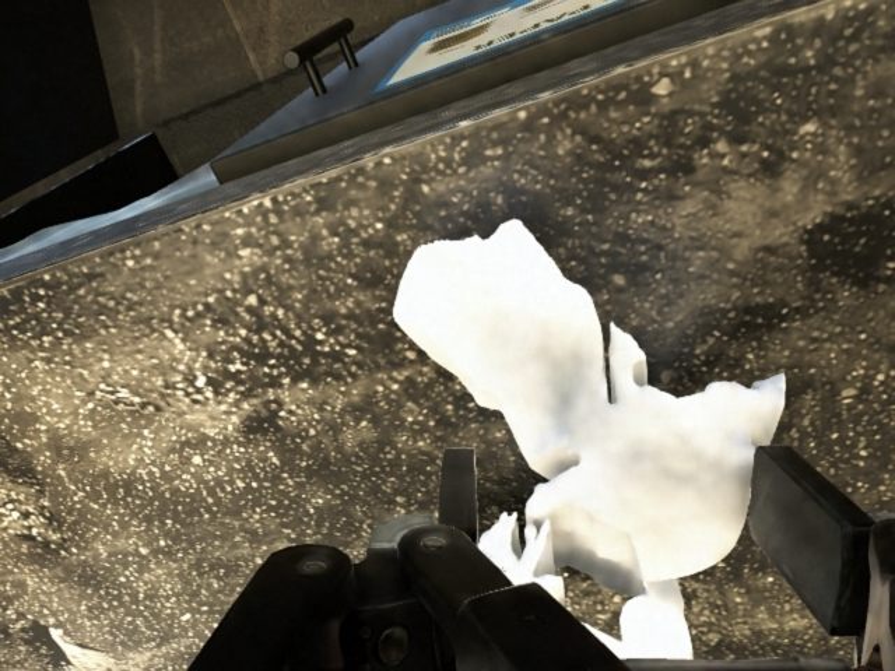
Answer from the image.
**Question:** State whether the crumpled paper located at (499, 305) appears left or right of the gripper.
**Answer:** left

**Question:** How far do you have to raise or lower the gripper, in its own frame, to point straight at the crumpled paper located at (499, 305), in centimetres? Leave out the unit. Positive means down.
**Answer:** -3.3

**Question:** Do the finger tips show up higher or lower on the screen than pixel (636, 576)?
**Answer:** higher

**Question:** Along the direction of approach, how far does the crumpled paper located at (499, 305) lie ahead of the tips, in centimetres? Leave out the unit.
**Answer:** 3.6

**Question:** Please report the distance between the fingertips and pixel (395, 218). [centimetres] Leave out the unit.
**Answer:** 10.8

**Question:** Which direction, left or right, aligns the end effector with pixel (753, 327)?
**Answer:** right

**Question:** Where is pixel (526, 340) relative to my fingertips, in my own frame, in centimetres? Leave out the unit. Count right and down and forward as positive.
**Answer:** [-1.6, -2.4, 3.2]

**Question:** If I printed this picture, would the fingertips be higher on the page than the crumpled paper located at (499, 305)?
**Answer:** no

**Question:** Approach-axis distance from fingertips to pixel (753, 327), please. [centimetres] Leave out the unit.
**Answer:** 7.4

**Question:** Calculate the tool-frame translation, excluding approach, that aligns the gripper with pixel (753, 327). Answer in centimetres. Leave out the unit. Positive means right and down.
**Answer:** [6.0, -1.8]

